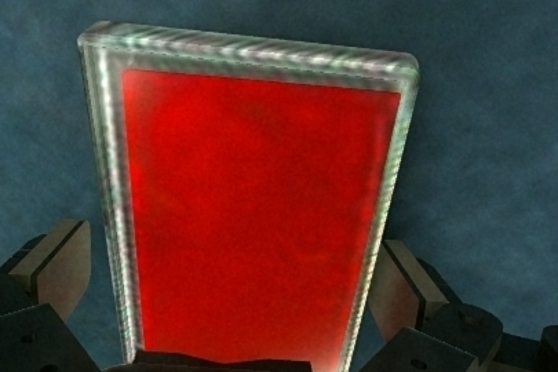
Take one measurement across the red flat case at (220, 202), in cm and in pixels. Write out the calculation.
Physical size ≈ 8.1 cm
Edges: (99, 190), (385, 220)
Apparent size = √((385 − 99)² + (220 − 190)²) = 288 px
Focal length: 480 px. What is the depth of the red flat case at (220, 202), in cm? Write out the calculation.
Distance = focal length × physical size ÷ apparent size = 480 × 8.1 ÷ 288 = 13.5 cm
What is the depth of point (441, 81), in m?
0.120
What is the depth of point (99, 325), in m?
0.190
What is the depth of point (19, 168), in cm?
15.8
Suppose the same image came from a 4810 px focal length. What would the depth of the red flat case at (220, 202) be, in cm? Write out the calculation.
Distance = focal length × physical size ÷ apparent size = 4810 × 8.1 ÷ 288 = 135.3 cm
